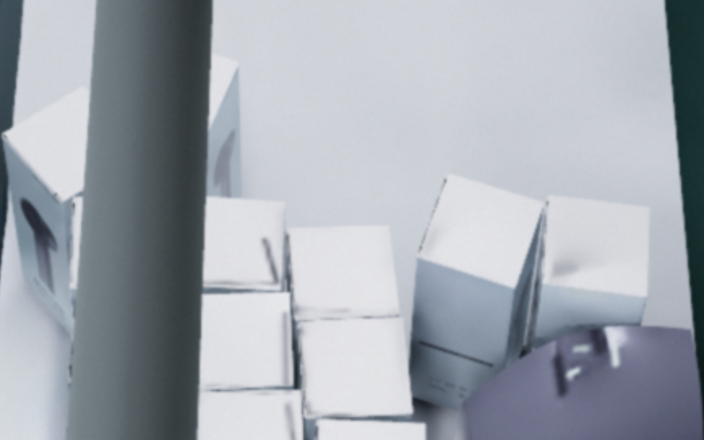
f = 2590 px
**How far is point (344, 375) from me, looking through this camera? Measure in m. Answer in a sentence.**
Point (344, 375) has a depth from the camera of 1.65 m.

**How far is point (396, 127) from me, looking through this camera? Measure in m. Answer in a sentence.**
Point (396, 127) has a depth from the camera of 1.99 m.

**How far is point (132, 336) from me, looking through this camera? Measure in m. Answer in a sentence.**
Point (132, 336) has a depth from the camera of 0.86 m.

**How far is point (369, 36) from me, looking through this camera? Measure in m. Answer in a sentence.**
Point (369, 36) has a depth from the camera of 2.04 m.

